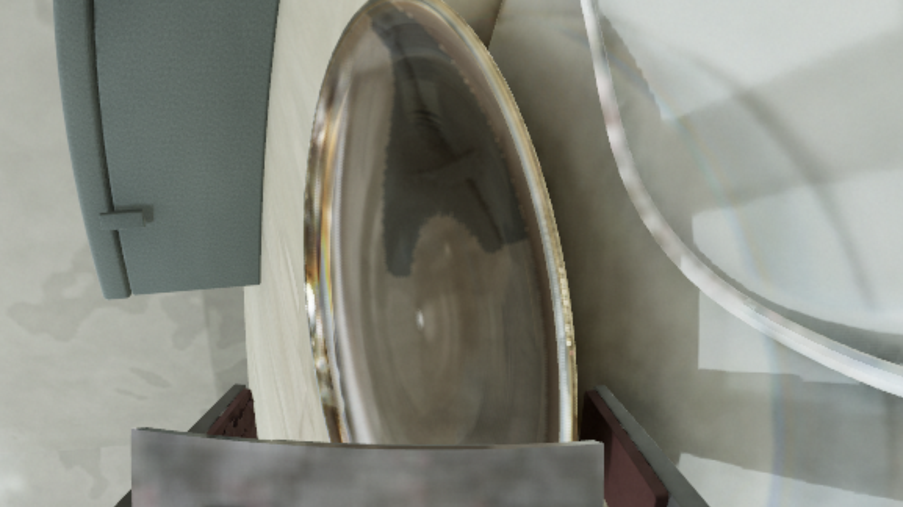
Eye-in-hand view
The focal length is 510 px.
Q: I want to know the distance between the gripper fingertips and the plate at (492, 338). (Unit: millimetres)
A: 69
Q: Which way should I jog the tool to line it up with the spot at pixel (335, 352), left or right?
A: left
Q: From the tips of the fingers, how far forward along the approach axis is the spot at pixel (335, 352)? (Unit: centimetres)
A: 24.1
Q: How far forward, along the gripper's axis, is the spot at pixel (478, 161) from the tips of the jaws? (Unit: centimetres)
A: 6.7
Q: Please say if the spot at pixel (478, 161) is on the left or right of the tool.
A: right
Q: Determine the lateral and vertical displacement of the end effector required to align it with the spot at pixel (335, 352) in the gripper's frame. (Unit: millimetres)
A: 72 left and 67 down
